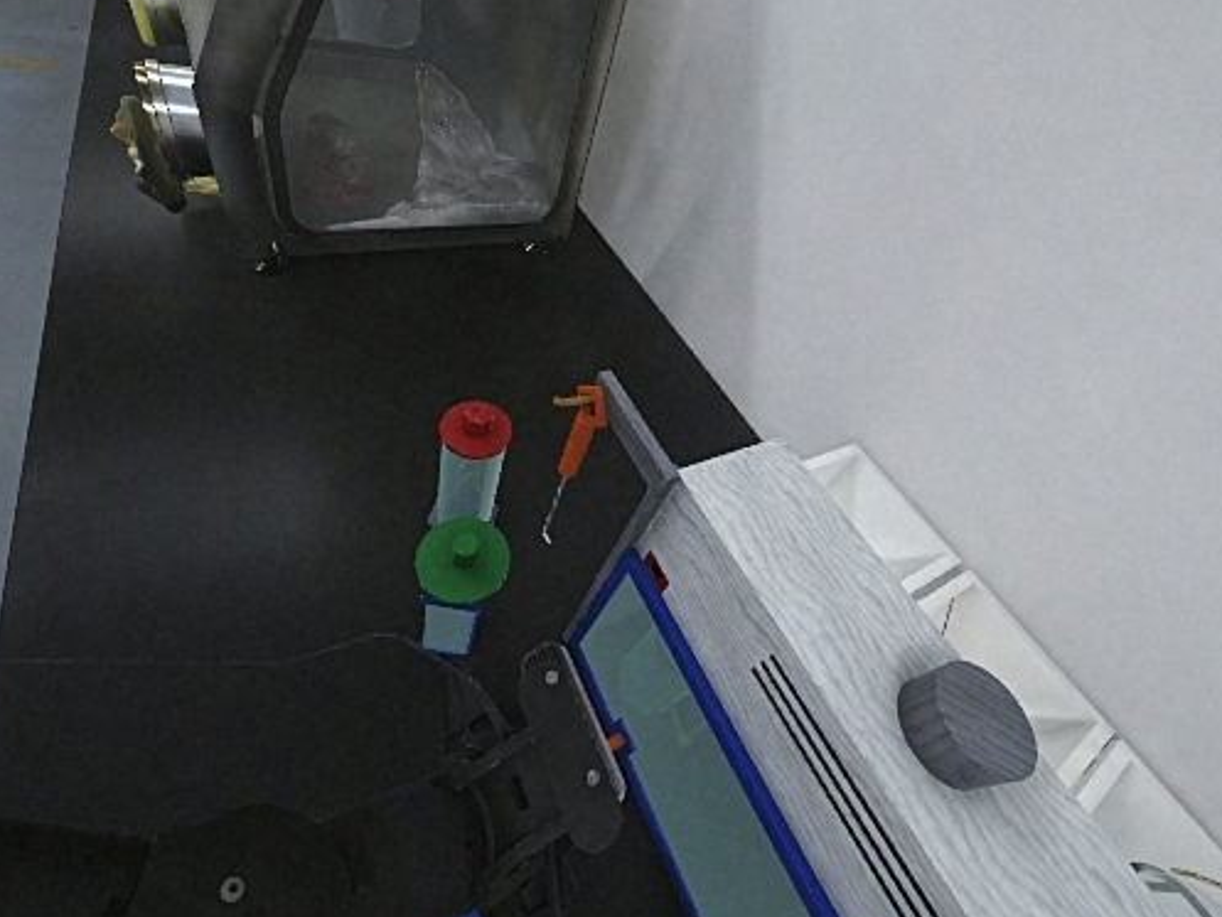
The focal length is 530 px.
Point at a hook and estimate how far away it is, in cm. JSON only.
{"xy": [574, 460], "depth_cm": 37.5}
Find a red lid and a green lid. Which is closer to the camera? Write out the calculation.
Red lid: at (480, 438), depth ≈ 43.1 cm
Green lid: at (475, 559), depth ≈ 38.8 cm
Compare the depths: 38.8 < 43.1
Answer: green lid
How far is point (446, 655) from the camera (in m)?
0.446
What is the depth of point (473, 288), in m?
0.786
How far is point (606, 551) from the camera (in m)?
0.555
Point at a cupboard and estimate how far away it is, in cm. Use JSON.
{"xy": [945, 844], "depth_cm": 20.8}
